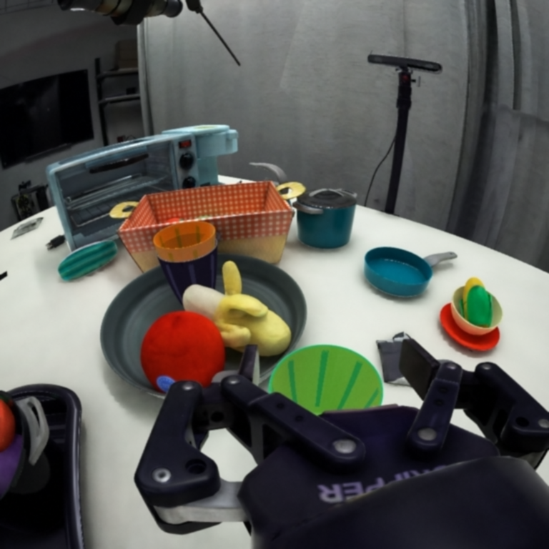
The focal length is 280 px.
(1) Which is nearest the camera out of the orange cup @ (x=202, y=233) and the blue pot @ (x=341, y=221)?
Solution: orange cup
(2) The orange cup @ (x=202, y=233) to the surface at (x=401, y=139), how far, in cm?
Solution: 51.5
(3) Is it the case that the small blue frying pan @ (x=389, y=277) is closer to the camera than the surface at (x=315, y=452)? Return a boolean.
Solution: False
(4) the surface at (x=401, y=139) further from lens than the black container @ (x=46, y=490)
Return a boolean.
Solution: True
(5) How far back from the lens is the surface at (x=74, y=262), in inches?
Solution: 16.3
